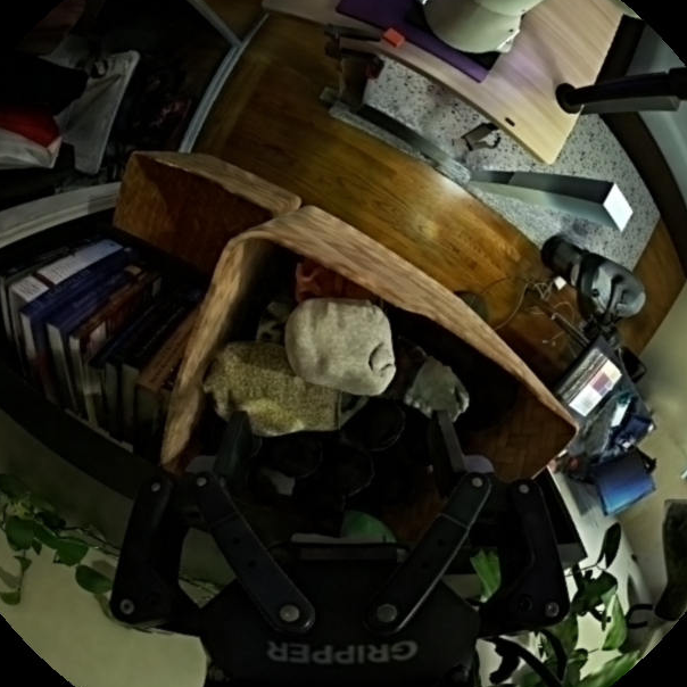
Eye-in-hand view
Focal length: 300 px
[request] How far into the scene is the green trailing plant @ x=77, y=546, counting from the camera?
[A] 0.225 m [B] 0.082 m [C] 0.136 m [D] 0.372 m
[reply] A
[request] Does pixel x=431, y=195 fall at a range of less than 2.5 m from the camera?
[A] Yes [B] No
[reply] A
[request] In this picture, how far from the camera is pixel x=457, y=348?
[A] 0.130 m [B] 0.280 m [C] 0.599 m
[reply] B
